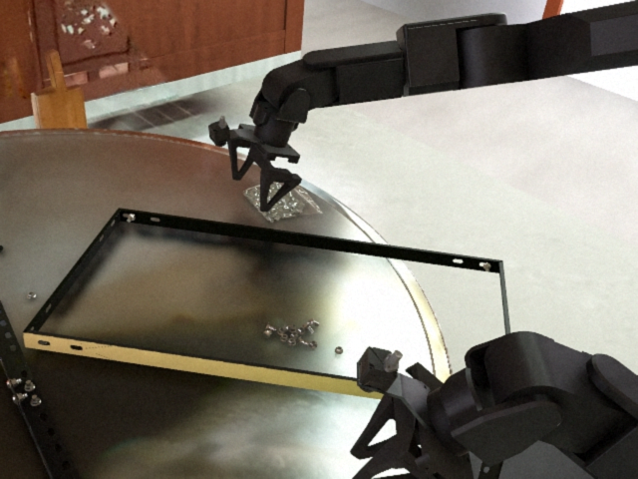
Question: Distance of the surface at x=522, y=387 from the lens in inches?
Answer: 19.1 inches

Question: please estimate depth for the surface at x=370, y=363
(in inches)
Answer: 19.8 inches

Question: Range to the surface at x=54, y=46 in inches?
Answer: 101.3 inches

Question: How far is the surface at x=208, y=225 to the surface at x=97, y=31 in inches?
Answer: 77.9 inches

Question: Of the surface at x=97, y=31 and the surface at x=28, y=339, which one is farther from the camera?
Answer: The surface at x=97, y=31

